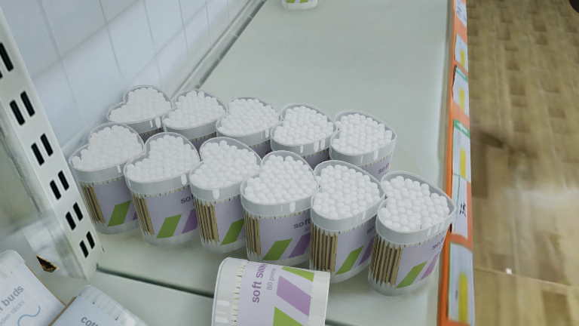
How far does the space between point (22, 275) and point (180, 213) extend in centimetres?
12.1

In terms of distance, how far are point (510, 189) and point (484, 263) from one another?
417 mm

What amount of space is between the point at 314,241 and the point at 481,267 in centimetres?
144.9

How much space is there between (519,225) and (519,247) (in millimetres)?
112

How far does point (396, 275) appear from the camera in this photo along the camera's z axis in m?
0.371

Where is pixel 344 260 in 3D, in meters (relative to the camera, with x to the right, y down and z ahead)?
(0.042, 0.074, 0.382)

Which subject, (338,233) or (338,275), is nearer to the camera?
(338,233)

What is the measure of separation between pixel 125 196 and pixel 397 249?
222 mm

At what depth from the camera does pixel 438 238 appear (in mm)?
361

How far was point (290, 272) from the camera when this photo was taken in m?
0.346

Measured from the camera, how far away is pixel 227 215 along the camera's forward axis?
39.3 centimetres

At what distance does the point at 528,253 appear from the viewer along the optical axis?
170.4 cm

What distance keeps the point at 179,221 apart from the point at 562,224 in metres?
1.764

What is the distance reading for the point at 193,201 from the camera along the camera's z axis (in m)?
0.407

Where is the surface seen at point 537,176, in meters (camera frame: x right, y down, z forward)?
(0.984, 0.055, 2.001)

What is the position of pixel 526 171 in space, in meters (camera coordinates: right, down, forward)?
(0.954, 0.035, 2.025)

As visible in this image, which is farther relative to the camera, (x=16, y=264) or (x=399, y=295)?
(x=399, y=295)

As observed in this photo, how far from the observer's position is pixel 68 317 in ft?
1.075

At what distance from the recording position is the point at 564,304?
1551mm

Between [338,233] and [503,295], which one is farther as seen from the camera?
[503,295]

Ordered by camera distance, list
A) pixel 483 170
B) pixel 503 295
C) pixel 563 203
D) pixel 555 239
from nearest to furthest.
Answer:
pixel 503 295, pixel 555 239, pixel 563 203, pixel 483 170

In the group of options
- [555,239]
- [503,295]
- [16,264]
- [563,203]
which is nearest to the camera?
[16,264]

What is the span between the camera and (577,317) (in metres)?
1.516
